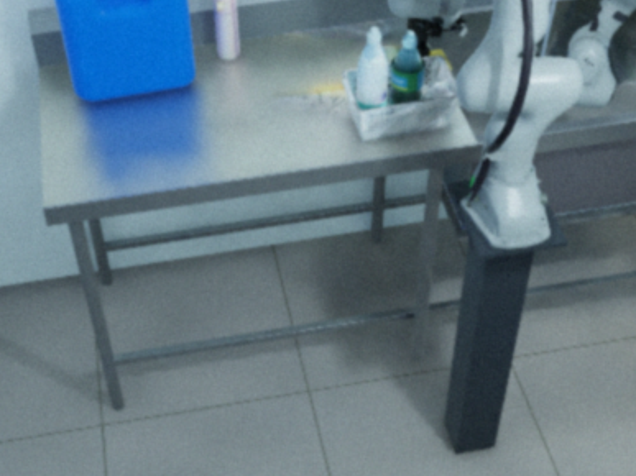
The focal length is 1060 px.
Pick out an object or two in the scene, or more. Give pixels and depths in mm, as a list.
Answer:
- pink thermos (230, 36): 2795 mm
- green bottle (405, 61): 2500 mm
- blue container (138, 43): 2618 mm

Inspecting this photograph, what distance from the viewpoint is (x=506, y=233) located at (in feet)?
7.695

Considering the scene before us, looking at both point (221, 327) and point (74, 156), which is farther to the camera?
point (221, 327)

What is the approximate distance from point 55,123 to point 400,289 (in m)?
1.318

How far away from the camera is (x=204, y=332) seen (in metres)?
3.348

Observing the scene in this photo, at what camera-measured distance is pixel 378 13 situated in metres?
2.952

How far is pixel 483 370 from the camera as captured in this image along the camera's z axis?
2.762 metres

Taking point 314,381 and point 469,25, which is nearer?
point 469,25

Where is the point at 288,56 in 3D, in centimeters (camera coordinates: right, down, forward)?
(-8.0, -49.4, 286.1)

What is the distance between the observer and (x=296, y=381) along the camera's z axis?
322.0cm

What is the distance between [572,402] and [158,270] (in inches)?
54.36

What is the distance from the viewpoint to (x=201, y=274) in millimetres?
3515

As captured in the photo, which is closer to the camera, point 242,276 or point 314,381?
point 314,381

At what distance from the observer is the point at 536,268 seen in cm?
353.6

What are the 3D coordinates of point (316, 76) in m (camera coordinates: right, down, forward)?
(-0.004, -0.430, 2.801)

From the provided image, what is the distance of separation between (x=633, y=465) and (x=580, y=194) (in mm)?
783

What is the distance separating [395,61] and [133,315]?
4.417ft

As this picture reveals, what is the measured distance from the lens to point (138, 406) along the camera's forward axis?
315.5 cm
